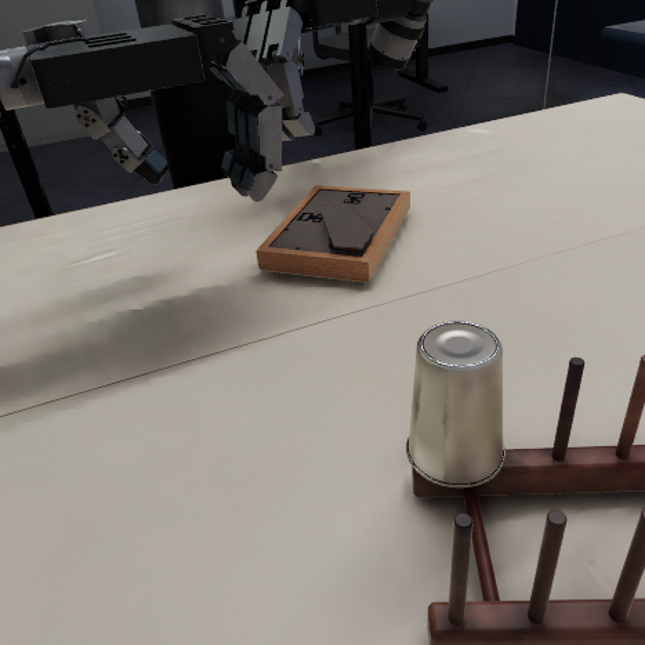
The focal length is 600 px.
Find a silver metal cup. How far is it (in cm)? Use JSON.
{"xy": [471, 354], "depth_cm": 32.3}
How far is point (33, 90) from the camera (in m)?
0.457
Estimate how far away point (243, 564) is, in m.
0.352
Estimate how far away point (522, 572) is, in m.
0.334
